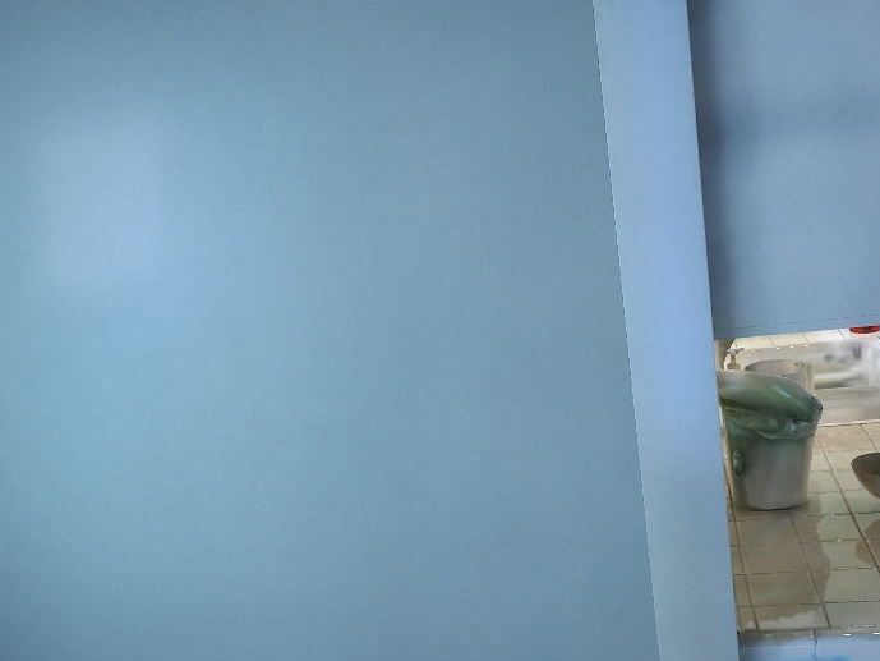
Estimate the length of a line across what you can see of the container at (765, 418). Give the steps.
True size: about 17.1 cm
Edges: (725, 414), (817, 425)
Apparent size = sqrt((817 - 725)^2 + (425 - 414)^2) = 93 px
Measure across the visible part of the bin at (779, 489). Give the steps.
True size: about 16.0 cm
Edges: (728, 460), (810, 470)
Apparent size = sqrt((810 - 728)^2 + (470 - 460)^2) = 83 px
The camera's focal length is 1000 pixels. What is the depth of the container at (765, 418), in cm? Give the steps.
Depth = focal length * true size / apparent size = 1000 * 17.1 / 93 = 183.9 cm
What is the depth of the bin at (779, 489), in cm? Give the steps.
Depth = focal length * true size / apparent size = 1000 * 16.0 / 83 = 192.8 cm
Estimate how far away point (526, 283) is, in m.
1.40
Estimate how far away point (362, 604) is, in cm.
157.5
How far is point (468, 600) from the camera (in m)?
1.54
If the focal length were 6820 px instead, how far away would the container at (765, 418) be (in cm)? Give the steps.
Depth = focal length * true size / apparent size = 6820 * 17.1 / 93 = 1254.0 cm
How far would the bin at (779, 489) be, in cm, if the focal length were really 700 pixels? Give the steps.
Depth = focal length * true size / apparent size = 700 * 16.0 / 83 = 134.9 cm
